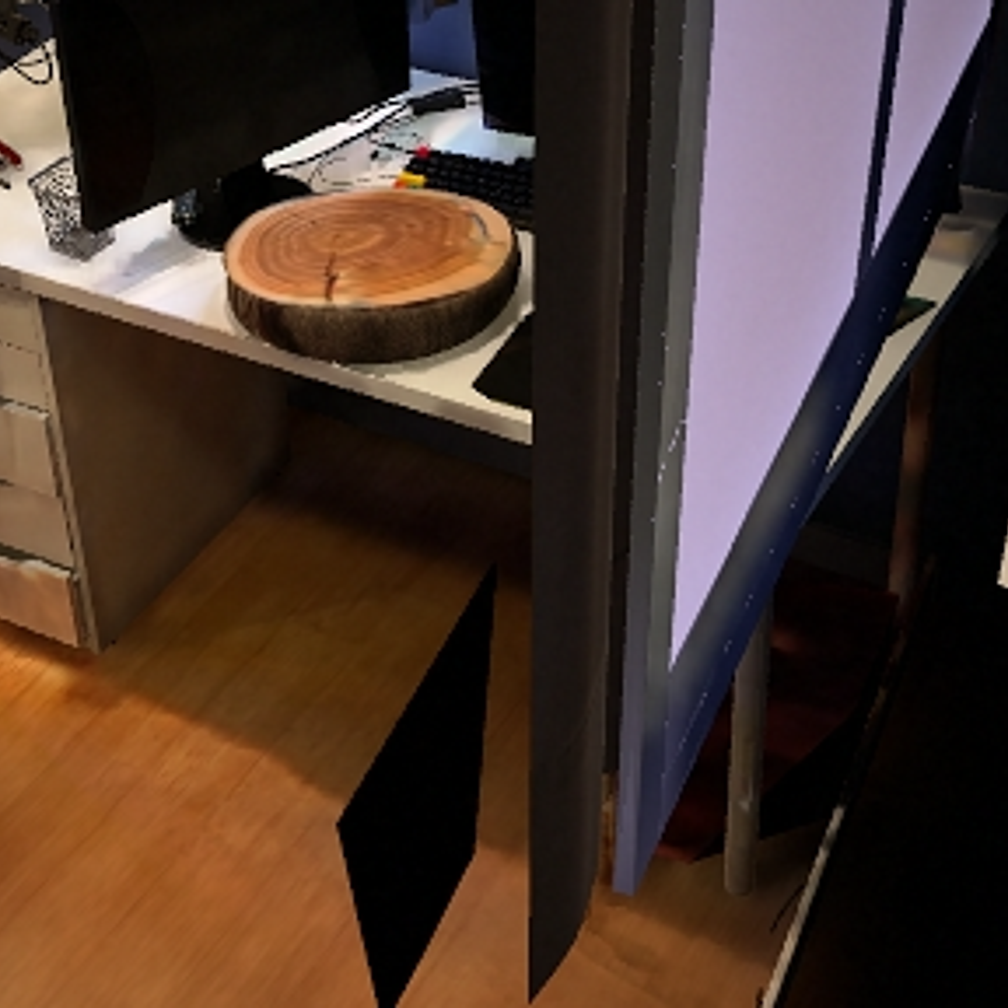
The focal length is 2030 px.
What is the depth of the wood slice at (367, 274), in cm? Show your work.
True span: about 37.2 cm
Opposite edges: (227, 274), (520, 274)
Span in pixels = 520 - 227 = 293 px
Depth = focal length * true span / span in pixels = 2030 * 37.2 / 293 = 257.7 cm
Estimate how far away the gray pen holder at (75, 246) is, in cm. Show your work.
True span: about 13.5 cm
Opposite edges: (42, 171), (90, 256)
Span in pixels = sqrt((90 - 42)^2 + (256 - 171)^2) = 98 px
Depth = focal length * true span / span in pixels = 2030 * 13.5 / 98 = 279.6 cm
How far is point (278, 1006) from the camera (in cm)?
267.0
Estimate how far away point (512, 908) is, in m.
2.77
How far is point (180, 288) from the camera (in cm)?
270.4
